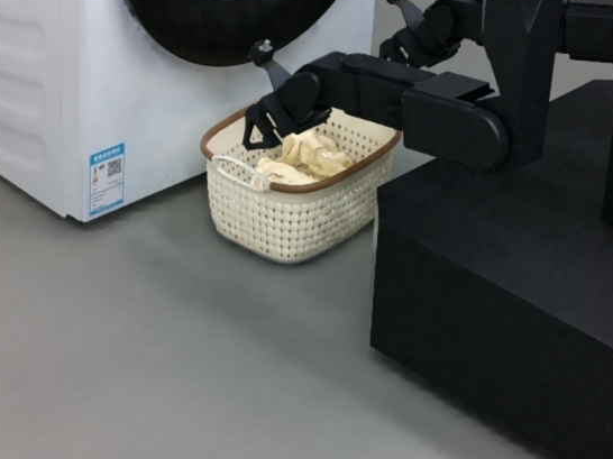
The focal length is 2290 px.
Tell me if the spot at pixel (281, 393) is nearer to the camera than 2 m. Nope.
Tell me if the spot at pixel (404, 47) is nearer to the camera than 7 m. Yep.
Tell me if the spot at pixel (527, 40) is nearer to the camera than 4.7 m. Yep.
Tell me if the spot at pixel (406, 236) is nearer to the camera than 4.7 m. Yep.
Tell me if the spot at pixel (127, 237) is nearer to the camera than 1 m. Nope.
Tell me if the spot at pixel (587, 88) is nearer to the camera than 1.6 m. Nope.
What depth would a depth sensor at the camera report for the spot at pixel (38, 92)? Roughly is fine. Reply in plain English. In camera coordinates, the spot at pixel (38, 92) has a depth of 3.4 m.
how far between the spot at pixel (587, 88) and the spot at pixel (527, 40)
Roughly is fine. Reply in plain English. Measured point to point, the spot at pixel (587, 88) and the spot at pixel (527, 40) are 0.6 m apart.
